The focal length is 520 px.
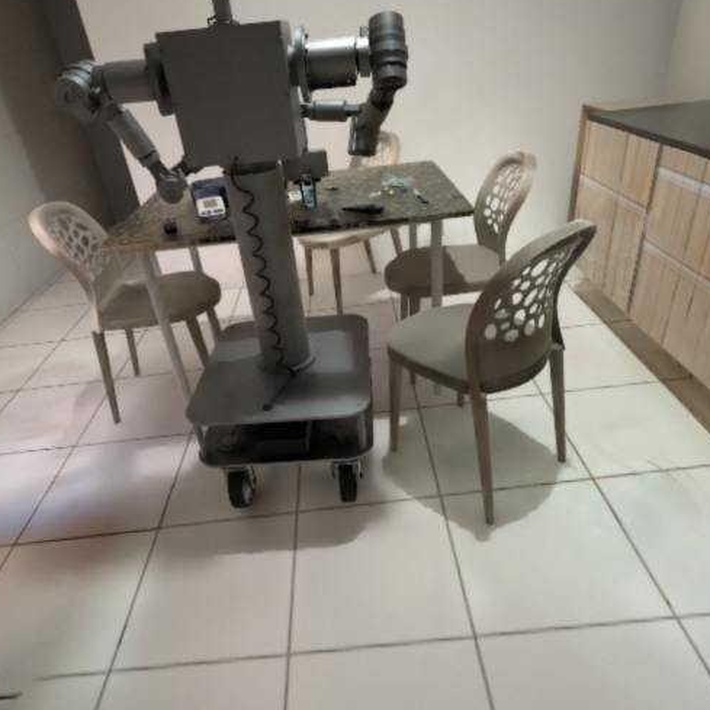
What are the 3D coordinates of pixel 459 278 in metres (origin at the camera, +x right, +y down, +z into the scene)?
(0.403, -0.296, 2.012)

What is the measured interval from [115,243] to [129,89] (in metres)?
0.58

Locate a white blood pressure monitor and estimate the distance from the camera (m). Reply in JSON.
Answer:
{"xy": [212, 212], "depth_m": 1.796}

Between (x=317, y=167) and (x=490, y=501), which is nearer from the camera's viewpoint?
(x=490, y=501)

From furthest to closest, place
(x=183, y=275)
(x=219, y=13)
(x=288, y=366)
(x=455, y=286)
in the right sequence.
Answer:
(x=183, y=275) > (x=455, y=286) > (x=288, y=366) > (x=219, y=13)

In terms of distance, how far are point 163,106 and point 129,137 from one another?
0.22m

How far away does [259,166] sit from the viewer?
1.32 meters

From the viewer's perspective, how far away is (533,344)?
4.725 ft

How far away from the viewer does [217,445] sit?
1613 mm

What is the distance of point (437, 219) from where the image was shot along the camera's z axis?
174.6 cm

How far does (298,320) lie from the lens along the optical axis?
1588 mm

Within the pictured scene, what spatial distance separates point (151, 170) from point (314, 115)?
0.52 meters

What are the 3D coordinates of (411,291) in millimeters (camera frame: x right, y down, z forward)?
(216, -244, 1995)

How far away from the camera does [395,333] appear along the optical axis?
169.3cm

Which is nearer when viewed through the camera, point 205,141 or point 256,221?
point 205,141

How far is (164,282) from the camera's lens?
2252 mm

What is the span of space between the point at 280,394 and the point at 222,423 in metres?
0.19

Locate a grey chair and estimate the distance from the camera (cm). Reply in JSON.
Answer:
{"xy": [442, 346], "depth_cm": 159.7}

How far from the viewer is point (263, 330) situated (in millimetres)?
1580
